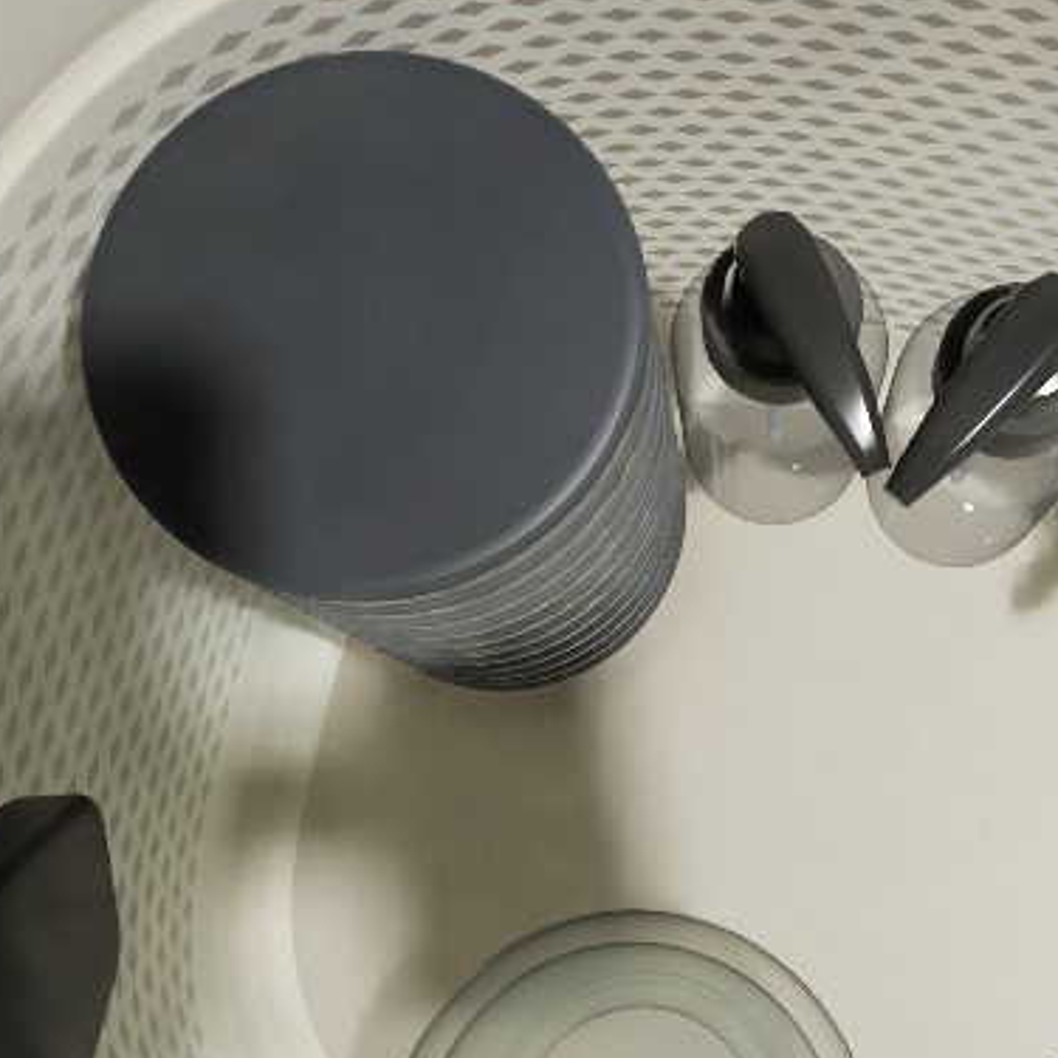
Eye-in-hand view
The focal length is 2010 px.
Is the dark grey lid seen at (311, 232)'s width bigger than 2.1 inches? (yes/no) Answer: Yes
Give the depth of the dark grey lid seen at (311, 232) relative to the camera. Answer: 10.9 inches
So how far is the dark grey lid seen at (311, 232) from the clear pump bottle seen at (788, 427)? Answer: 4.1 inches
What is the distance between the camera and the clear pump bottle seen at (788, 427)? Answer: 13.8 inches
